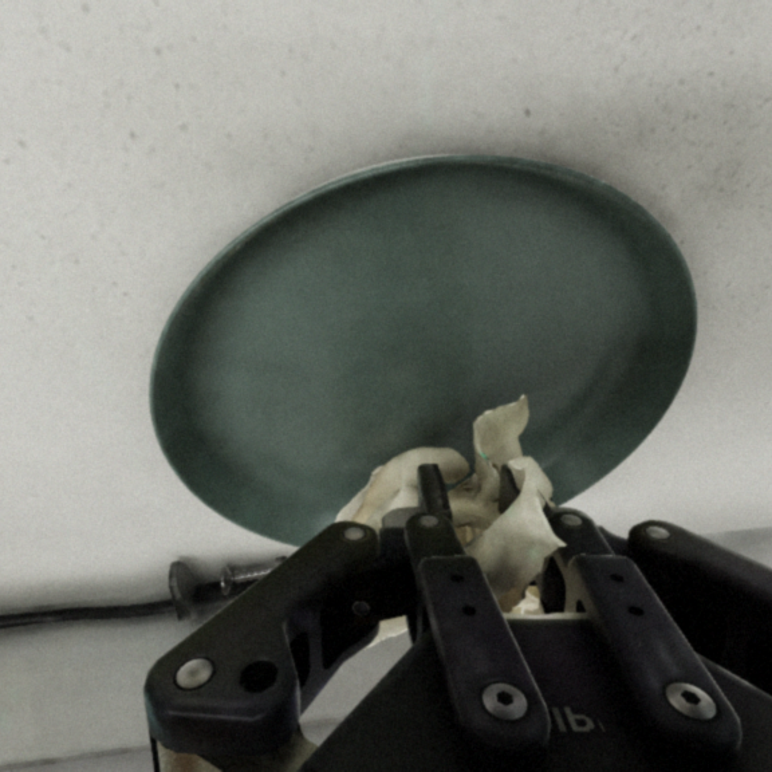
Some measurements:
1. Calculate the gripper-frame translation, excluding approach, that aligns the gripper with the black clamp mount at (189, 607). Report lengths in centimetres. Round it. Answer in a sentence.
Correction is 17 centimeters to the left and 17 centimeters down.
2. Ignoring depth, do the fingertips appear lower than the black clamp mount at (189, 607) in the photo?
No.
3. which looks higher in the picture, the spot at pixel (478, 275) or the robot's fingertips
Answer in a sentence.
In the picture, the spot at pixel (478, 275) appears higher than the robot's fingertips.
